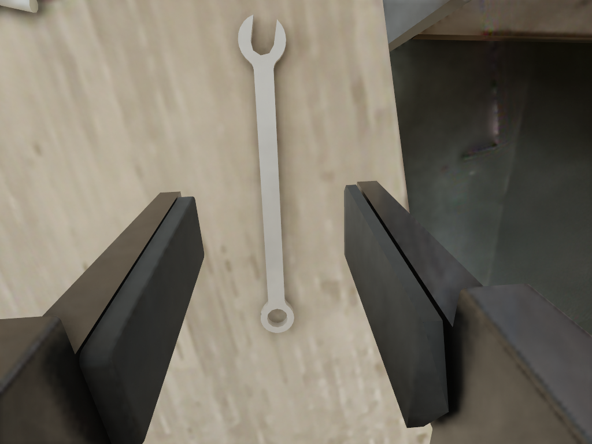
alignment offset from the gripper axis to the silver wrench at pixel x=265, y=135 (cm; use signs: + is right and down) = [-0.2, -0.3]
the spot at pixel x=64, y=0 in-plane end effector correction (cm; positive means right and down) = [-7.1, -4.9]
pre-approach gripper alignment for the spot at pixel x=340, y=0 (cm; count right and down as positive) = [+2.7, -4.9]
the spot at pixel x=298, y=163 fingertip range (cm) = 7.4
